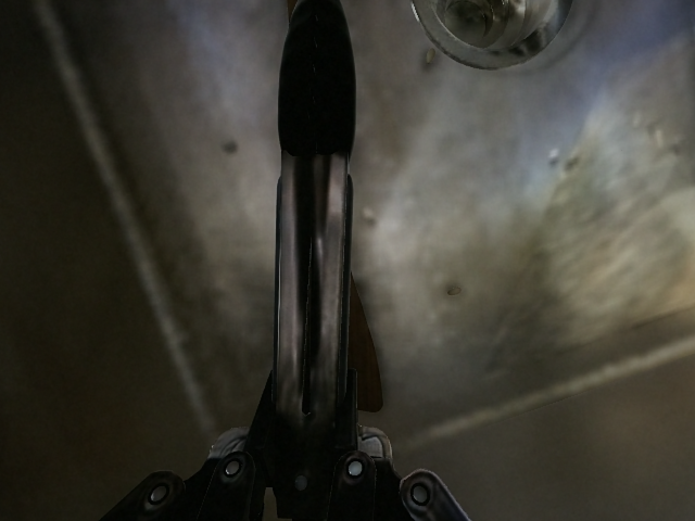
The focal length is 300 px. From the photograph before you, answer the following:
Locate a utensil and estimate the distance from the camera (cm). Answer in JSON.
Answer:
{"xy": [318, 175], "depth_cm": 12.4}

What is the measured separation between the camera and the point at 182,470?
0.568 feet

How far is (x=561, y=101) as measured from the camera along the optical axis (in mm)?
199

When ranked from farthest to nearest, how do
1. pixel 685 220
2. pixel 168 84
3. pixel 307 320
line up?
1. pixel 685 220
2. pixel 168 84
3. pixel 307 320

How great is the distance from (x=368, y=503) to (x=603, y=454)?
16.5cm

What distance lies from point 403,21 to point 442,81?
0.045 meters

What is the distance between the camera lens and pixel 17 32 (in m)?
0.160

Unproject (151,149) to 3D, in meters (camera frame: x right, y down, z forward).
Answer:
(-0.123, -0.070, 0.189)

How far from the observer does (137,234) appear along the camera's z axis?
0.193 meters

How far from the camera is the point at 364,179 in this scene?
19.7cm

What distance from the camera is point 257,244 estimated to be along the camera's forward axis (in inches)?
7.78

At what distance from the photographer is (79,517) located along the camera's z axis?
0.378 feet

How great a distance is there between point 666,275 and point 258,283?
294mm

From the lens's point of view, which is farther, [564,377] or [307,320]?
[564,377]

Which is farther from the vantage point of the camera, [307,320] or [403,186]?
[403,186]

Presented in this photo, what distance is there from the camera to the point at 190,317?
200 millimetres

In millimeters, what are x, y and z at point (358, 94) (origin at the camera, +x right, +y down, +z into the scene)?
(8, -108, 193)

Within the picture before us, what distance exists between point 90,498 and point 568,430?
249mm
